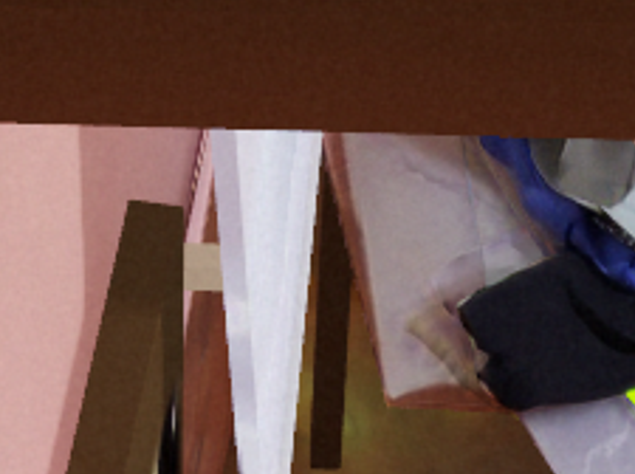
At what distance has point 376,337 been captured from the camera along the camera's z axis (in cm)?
442.1

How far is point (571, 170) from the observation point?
4.437m

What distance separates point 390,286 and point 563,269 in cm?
18.3

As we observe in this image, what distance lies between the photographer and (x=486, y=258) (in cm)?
448.6

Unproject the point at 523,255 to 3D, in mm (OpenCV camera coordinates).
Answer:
(216, 19, 4491)

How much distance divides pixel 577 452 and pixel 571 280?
185mm

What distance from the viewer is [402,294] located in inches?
175.49

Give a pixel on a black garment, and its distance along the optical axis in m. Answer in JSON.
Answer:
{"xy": [543, 314], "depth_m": 4.394}

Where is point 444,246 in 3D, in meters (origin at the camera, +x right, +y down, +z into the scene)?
(0.133, 0.010, 4.501)

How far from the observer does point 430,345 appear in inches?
173.98

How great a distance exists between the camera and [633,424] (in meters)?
4.370

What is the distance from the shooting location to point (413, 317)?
4440 mm

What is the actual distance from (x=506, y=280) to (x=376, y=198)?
208mm

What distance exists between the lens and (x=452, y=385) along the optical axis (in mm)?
4390

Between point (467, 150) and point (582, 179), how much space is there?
190mm
